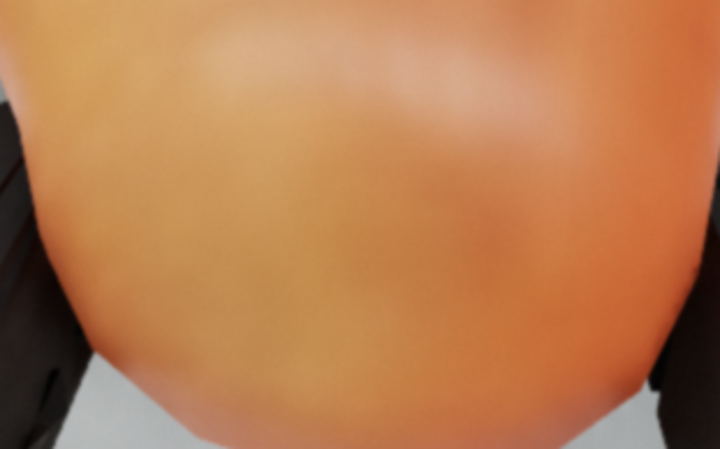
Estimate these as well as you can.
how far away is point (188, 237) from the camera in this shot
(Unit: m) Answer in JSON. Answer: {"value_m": 0.045}
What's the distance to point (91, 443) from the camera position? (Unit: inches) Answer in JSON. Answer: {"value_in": 5.6}
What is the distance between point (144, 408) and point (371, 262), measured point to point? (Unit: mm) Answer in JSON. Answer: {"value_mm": 108}
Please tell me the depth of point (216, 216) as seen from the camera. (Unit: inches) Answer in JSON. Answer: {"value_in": 1.7}
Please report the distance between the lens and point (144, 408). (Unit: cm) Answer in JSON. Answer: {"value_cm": 14.3}
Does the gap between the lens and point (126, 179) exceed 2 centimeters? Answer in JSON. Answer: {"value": true}
